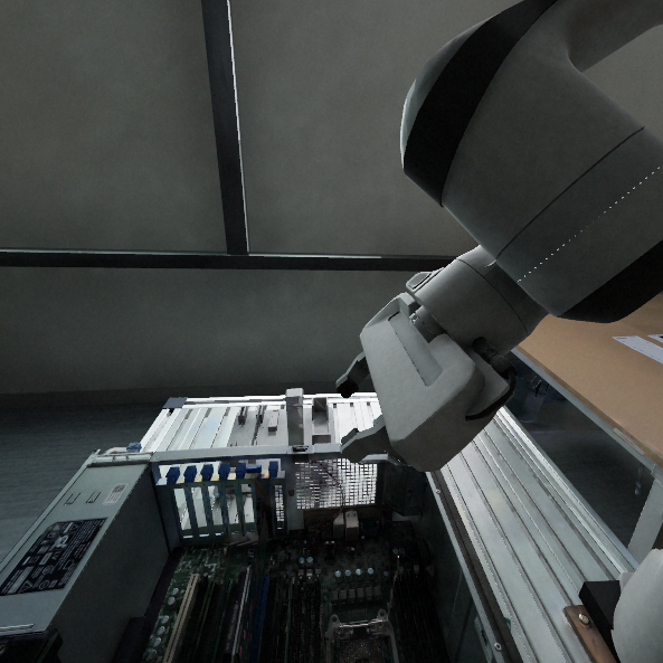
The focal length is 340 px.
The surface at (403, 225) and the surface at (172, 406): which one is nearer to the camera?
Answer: the surface at (172, 406)
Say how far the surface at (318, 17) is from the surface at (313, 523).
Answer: roughly 1880 millimeters
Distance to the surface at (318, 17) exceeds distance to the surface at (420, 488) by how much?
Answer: roughly 969 millimeters
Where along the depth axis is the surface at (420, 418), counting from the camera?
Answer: roughly 206 millimeters
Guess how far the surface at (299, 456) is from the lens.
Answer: roughly 443 millimeters
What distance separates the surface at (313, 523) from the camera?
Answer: roughly 499 millimeters
